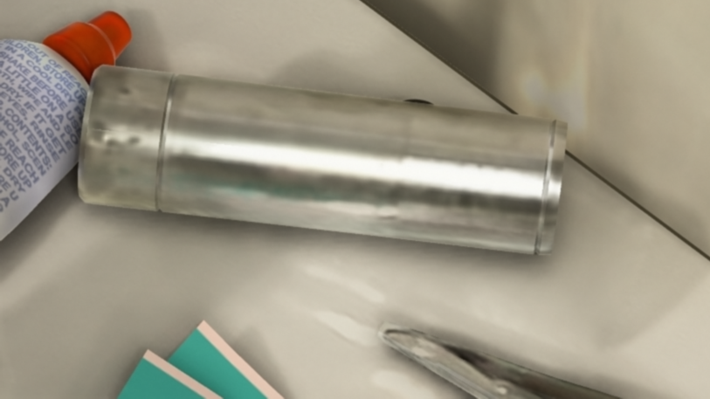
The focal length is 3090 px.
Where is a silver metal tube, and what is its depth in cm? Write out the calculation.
Location: (426, 153)
Edges: (81, 131), (560, 186)
Apparent size = √((560 − 81)² + (186 − 131)²) = 482 px
Physical size ≈ 8.1 cm
Depth = focal length × physical size / apparent size = 3090 × 8.1 / 482 = 51.9 cm
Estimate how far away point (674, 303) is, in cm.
52.8
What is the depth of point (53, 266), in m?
0.522
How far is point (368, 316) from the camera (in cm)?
52.1
